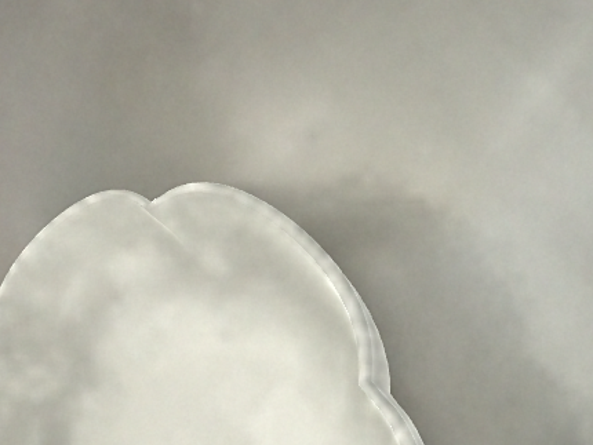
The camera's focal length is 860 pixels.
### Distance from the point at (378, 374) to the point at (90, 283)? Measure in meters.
0.136 metres.

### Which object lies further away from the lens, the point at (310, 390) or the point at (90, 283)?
The point at (90, 283).

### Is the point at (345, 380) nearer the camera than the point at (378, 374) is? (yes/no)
No.

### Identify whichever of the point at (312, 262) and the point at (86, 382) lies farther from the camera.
The point at (86, 382).

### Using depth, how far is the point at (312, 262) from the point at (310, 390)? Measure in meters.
0.053 metres.

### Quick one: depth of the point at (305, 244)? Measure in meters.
0.225 metres.

